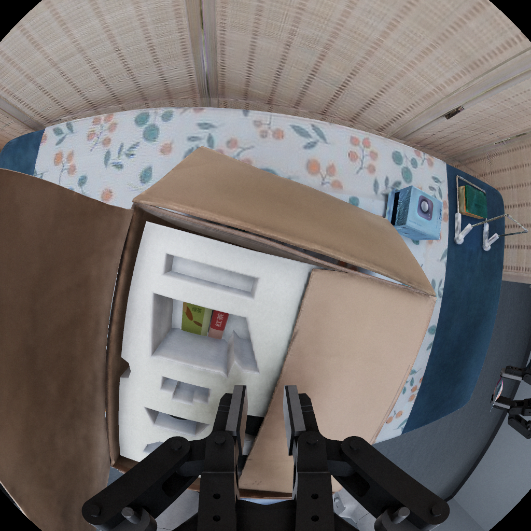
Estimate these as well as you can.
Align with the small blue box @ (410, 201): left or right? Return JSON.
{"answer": "right"}
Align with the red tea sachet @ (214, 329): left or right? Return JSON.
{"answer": "left"}
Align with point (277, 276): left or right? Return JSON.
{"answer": "right"}
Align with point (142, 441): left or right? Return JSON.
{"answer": "left"}
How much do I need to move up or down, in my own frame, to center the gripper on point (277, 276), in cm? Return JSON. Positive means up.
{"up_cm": 4.9}
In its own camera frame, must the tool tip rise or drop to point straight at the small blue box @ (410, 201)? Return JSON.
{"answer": "up"}
